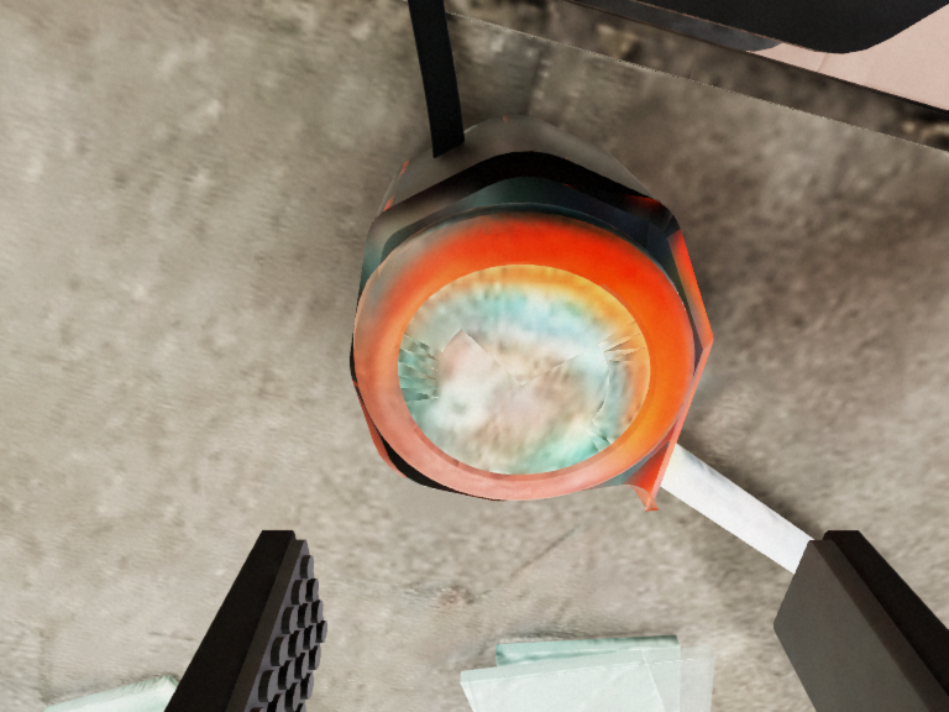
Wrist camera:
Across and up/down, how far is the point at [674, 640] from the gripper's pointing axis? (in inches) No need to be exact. 2 in right; 4 in down
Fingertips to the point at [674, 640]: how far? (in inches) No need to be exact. 5 in
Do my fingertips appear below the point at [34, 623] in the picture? No
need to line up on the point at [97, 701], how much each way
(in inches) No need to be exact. 6 in left; 5 in down
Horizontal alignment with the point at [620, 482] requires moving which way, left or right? Right
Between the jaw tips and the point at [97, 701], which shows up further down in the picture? The point at [97, 701]
